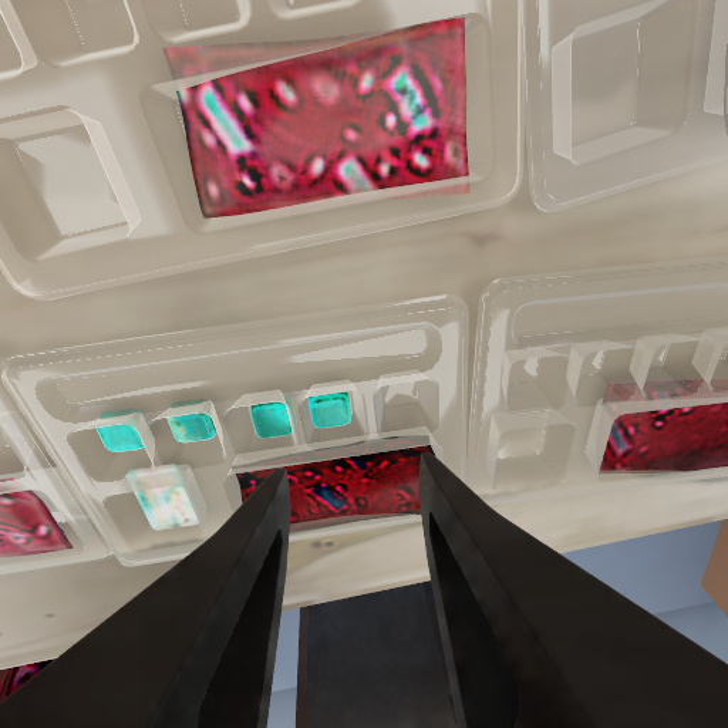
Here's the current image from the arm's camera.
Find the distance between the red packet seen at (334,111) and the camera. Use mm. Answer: Approximately 110 mm
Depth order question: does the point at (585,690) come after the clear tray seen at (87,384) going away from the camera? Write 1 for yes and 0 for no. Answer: 0
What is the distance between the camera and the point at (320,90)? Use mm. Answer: Approximately 106 mm
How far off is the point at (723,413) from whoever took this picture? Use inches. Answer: Approximately 6.8 in
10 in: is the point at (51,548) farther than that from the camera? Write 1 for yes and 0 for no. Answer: 0
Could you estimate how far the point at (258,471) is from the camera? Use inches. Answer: Approximately 6.5 in
